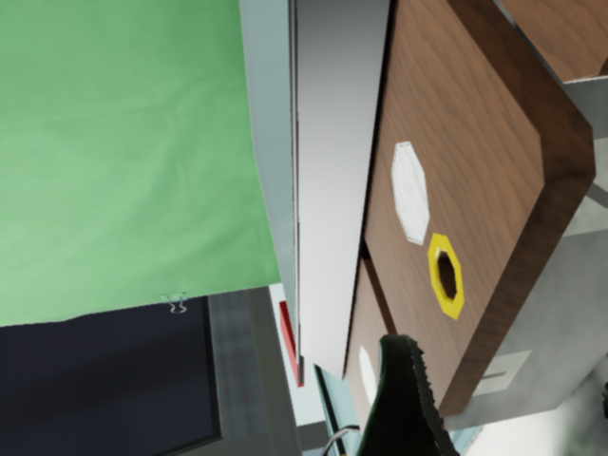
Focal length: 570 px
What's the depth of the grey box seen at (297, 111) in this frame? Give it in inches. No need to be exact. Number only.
8

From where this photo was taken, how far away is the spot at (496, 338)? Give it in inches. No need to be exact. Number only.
6

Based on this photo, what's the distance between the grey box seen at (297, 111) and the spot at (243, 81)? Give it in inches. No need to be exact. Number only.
12

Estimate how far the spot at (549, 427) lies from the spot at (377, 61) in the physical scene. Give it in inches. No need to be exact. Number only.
11

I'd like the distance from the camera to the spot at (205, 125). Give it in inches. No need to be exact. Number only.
21

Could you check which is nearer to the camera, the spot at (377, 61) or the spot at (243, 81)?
spot at (377, 61)

